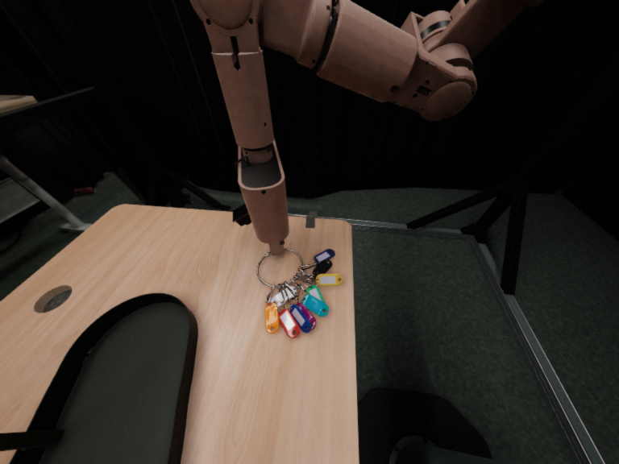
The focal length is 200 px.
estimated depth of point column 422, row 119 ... 1.3 m
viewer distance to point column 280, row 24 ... 0.2 m
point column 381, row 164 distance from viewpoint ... 1.5 m
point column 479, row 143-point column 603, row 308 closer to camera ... Point column 603, row 308
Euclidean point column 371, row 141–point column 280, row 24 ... 1.4 m
